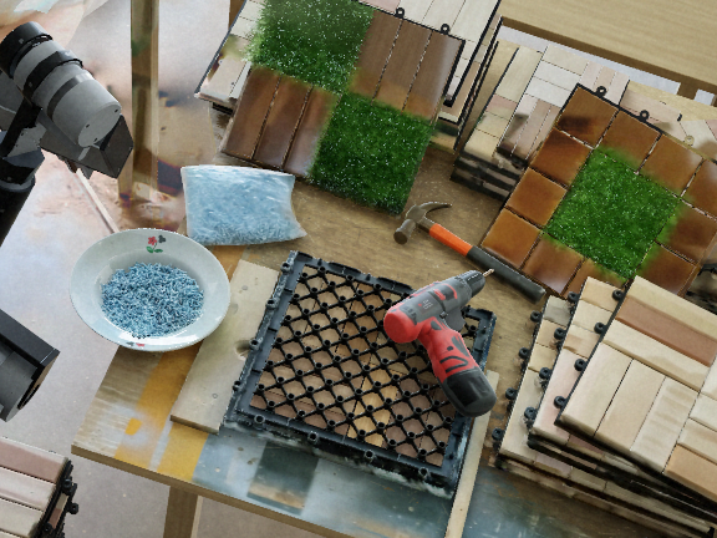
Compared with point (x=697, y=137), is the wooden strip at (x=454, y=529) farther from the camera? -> No
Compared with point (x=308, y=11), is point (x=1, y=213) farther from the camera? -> No
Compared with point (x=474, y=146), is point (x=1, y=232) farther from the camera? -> No
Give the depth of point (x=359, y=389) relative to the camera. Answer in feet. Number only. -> 5.9
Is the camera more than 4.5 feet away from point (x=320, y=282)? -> Yes
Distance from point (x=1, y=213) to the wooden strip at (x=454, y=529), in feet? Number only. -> 2.4
